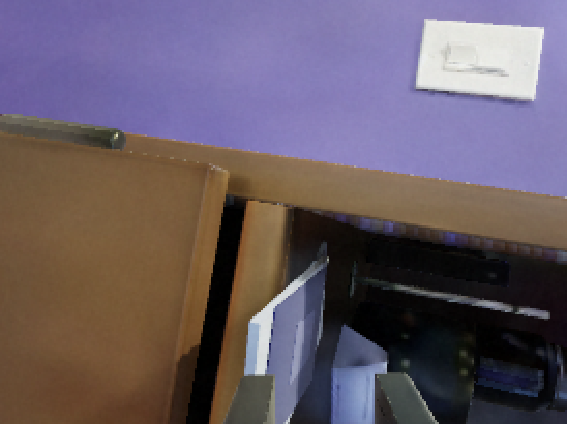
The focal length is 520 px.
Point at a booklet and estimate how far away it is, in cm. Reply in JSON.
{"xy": [280, 331], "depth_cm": 14.9}
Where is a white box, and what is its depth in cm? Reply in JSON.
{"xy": [350, 412], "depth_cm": 37.7}
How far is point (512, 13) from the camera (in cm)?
56.6
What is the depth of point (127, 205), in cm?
16.1
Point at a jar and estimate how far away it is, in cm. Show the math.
Pixel: (543, 383)
Edges: (513, 409), (529, 330)
Span in the image = √((529 - 513)² + (409 - 330)²) = 81 px
Real span ≈ 6.4 cm
Depth = focal length × real span / span in the image = 520 × 6.4 / 81 = 41.1 cm
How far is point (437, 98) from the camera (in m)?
0.57
